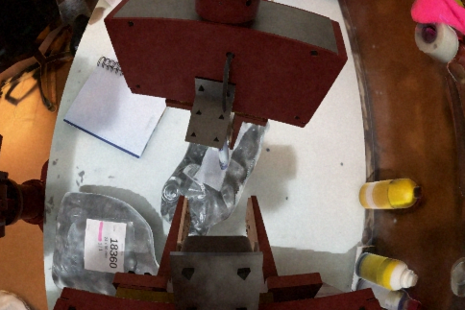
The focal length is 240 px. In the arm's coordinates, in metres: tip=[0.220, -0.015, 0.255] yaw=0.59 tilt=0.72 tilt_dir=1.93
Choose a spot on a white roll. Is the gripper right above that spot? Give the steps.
White roll: pixel (445, 42)
Spot straight below the gripper: (191, 203)
Offset right in the image ≈ 0.330 m
Offset up in the image ≈ 0.218 m
Image right, in the arm's axes = (cos(yaw), sin(yaw)) = (cos(0.59), sin(0.59)) = (0.831, 0.556)
Image up, in the arm's axes = (-sin(yaw), cos(yaw)) = (-0.556, 0.831)
Move = offset right × image right + offset up × image up = 0.330 × (0.831, 0.556) + 0.218 × (-0.556, 0.831) = (0.153, 0.365) m
New position = tip + move = (0.220, -0.015) + (0.153, 0.365) = (0.373, 0.350) m
Distance to move = √(0.153² + 0.365²) = 0.396 m
Lined up (within 0.02 m)? 0.396 ≥ 0.02, so no
